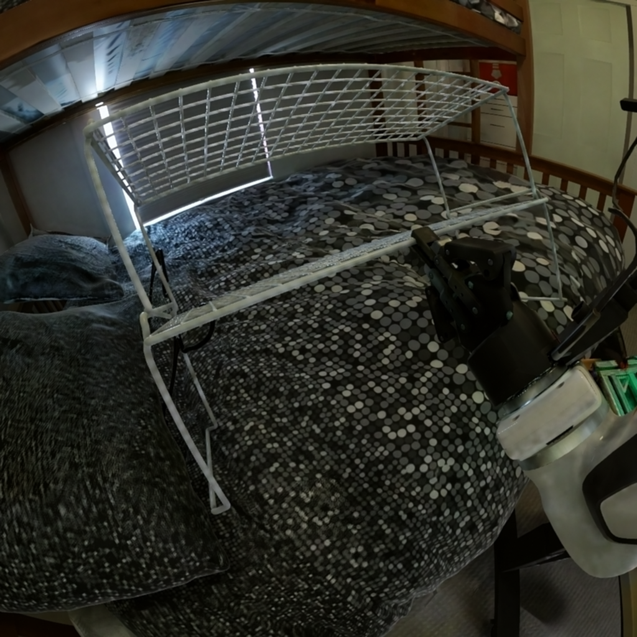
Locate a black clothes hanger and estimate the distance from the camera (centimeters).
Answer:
(180,342), 42.5 centimeters

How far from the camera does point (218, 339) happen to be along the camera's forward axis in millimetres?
626

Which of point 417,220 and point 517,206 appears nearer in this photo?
point 517,206

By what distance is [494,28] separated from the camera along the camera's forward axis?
68.4 cm

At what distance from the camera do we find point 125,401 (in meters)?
0.375

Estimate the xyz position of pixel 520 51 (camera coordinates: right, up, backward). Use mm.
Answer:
(860, 1132, -823)

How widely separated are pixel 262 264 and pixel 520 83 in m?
1.415

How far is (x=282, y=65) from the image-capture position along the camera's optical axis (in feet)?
4.264

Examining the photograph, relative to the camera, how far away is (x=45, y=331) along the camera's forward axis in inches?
16.68

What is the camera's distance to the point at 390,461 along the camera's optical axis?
40.6 cm

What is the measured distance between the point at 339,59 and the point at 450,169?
3.054 ft

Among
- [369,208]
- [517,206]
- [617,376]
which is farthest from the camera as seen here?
[369,208]

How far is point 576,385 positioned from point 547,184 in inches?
61.61

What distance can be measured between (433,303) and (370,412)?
22.6cm

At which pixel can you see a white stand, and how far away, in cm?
(89,136), 19.0 cm

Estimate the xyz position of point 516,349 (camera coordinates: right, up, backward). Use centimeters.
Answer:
(14.0, -2.2, -19.7)

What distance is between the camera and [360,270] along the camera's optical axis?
73.7cm

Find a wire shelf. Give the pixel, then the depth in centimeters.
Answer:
(361, 256), 26.9 centimeters

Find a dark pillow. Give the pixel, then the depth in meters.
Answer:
(63, 264), 0.688 meters

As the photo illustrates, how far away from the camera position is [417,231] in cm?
28.8

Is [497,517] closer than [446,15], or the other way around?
[497,517]
